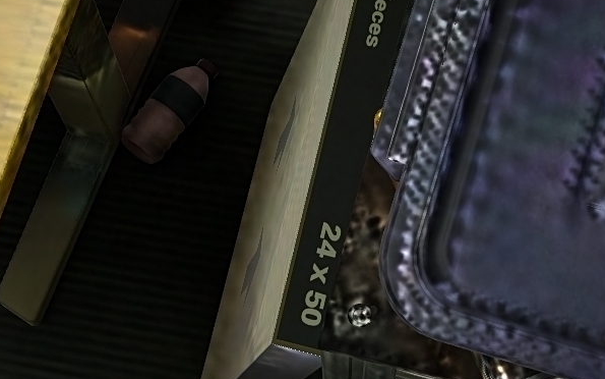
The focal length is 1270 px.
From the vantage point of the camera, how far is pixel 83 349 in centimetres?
152.2

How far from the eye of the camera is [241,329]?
3.723ft

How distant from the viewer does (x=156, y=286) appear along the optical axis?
5.064 feet

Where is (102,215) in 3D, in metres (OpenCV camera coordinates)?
(-0.247, 0.032, 1.572)

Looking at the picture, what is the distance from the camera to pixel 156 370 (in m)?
1.513

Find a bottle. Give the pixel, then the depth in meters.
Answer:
(146,130), 1.546 meters

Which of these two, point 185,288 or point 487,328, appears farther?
point 185,288

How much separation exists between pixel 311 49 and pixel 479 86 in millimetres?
560

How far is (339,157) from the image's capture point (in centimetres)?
90.9

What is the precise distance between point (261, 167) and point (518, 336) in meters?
0.836

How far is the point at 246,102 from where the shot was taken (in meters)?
1.613

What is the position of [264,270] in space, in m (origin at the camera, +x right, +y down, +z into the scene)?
(-0.031, 0.068, 1.064)

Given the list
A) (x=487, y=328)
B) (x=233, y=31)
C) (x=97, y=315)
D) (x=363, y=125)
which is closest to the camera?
(x=487, y=328)

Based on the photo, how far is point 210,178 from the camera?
1.583 m

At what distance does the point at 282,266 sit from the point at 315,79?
0.206 metres

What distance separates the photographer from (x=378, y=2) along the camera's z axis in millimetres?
944

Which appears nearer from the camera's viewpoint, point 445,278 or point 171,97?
point 445,278

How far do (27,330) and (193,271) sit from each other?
0.210m
